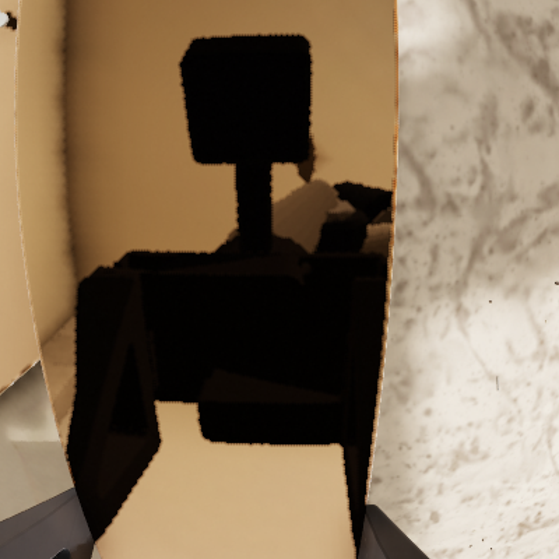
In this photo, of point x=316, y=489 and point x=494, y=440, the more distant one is point x=494, y=440.
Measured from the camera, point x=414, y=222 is 18.7 cm away.
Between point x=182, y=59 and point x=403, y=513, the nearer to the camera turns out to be point x=182, y=59.
